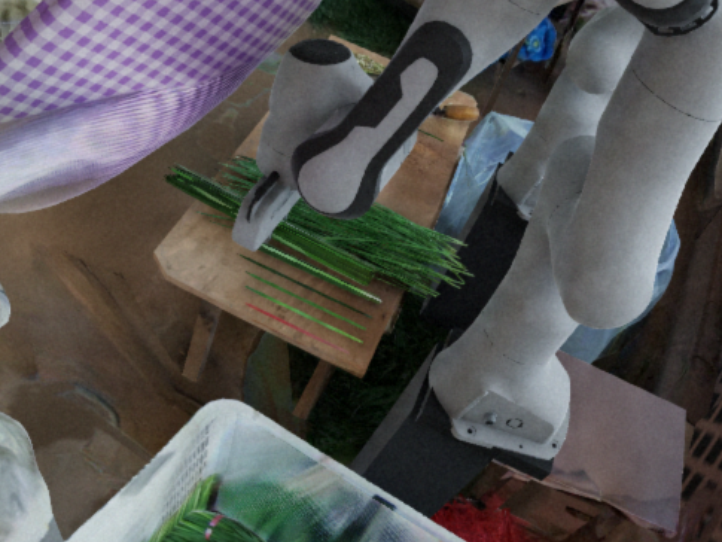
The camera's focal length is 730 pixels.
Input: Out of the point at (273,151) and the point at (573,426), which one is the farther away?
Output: the point at (573,426)
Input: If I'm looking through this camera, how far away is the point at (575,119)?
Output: 1196 mm
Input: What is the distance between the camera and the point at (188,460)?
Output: 1069 mm
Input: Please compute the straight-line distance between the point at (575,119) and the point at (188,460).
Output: 839 mm
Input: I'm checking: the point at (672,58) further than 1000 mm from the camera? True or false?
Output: false
